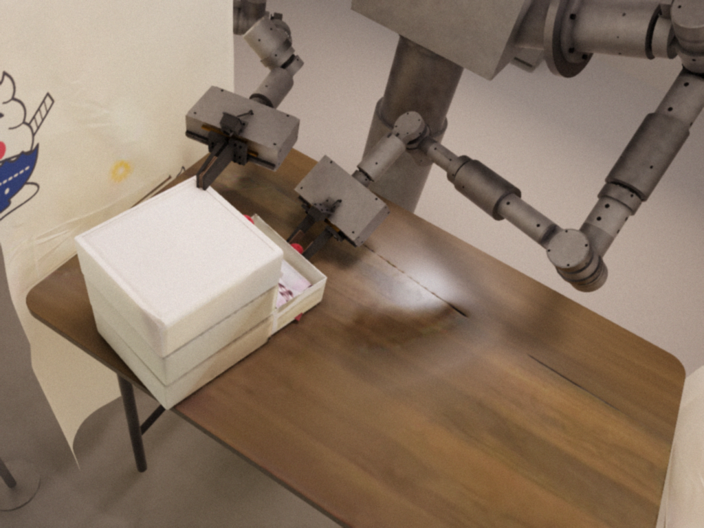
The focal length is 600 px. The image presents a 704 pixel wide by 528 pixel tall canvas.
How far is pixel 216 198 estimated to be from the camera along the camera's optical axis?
840 millimetres

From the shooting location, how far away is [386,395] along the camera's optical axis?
95.1 cm

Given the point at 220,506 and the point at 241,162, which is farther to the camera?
the point at 220,506

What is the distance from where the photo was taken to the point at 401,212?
1.22 meters

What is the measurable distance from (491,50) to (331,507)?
75.5 centimetres

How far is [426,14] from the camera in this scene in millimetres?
1025

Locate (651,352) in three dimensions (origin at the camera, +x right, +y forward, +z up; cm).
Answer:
(55.3, 111.2, -16.3)

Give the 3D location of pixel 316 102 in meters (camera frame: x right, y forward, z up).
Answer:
(-0.156, 2.648, 0.712)

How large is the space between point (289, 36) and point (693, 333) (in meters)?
1.85

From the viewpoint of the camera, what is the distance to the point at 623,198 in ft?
2.85

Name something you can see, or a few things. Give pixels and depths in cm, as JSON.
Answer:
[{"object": "white drawer cabinet", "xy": [208, 273], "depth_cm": 75.7}]

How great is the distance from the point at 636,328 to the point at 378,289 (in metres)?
1.46

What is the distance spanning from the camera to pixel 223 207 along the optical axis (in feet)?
2.74

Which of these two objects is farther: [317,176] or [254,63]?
[254,63]

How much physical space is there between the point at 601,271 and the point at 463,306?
0.27m

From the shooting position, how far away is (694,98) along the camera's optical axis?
867 millimetres

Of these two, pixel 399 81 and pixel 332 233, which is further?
pixel 399 81

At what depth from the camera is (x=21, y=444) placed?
59.40 inches
